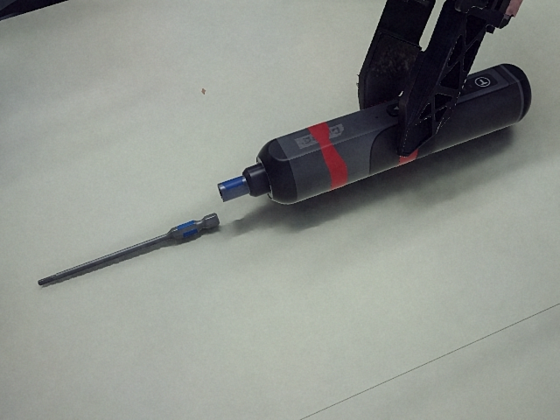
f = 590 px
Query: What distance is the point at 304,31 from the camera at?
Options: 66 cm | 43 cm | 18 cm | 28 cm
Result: 43 cm
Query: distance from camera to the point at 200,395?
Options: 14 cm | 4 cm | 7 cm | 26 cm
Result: 26 cm
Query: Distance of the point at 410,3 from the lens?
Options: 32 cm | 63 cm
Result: 32 cm
